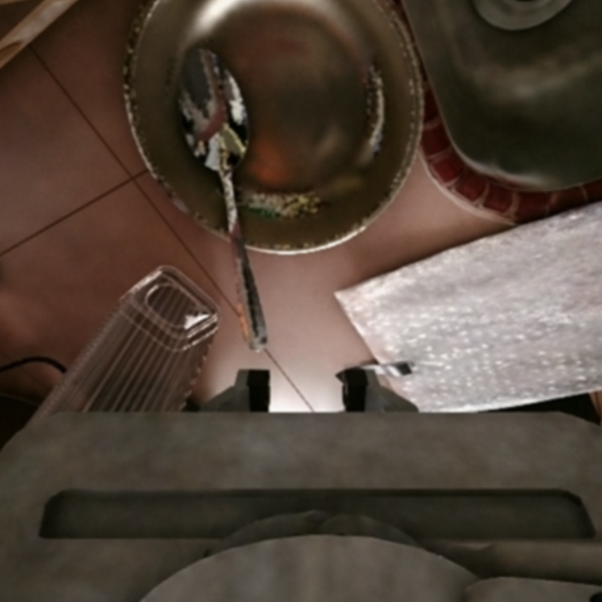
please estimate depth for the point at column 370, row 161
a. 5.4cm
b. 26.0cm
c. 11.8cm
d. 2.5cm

b. 26.0cm

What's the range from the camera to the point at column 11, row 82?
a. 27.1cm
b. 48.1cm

a. 27.1cm

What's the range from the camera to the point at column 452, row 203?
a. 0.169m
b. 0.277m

b. 0.277m

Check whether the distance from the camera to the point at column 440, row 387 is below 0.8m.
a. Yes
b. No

a. Yes

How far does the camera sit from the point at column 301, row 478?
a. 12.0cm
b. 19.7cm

a. 12.0cm

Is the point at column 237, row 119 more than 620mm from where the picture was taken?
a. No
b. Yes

a. No

